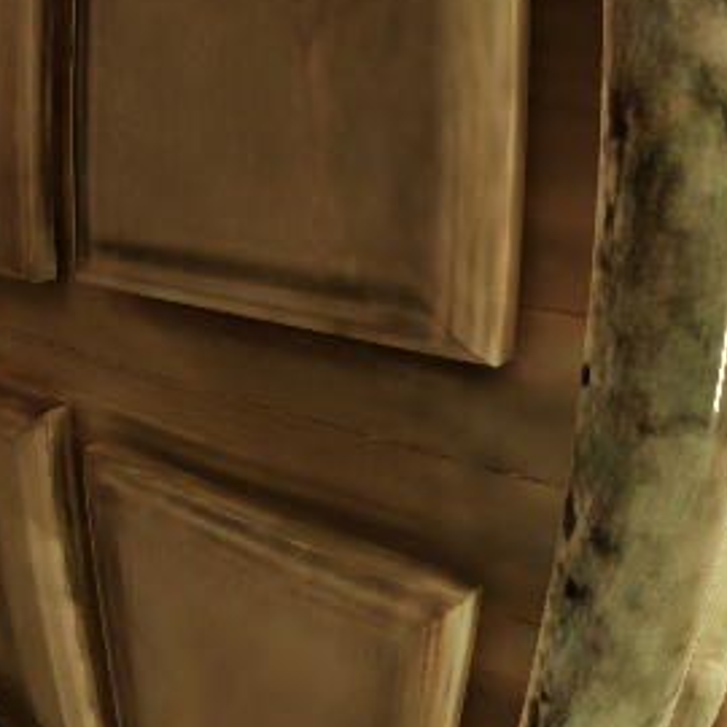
**Question:** For this photo, is the point at <389, 87> or the point at <224, 189> closer to the camera?
**Answer:** the point at <389, 87>

**Question:** I need to know if the point at <133, 375> is closer than 20 cm to the camera.
**Answer:** no

**Question:** How far away from the viewer does the point at <211, 9> sit?
**Answer:** roughly 16.1 cm

**Question:** what is distance of the point at <405, 238> to the camera
**Answer:** roughly 14.8 cm

**Question:** How far away from the viewer does the point at <426, 197> sit?
**Answer:** roughly 14.3 cm

**Question:** In three-dimensional space, how far apart are the point at <133, 375> and the point at <661, 507>?
**Answer:** roughly 17.6 cm

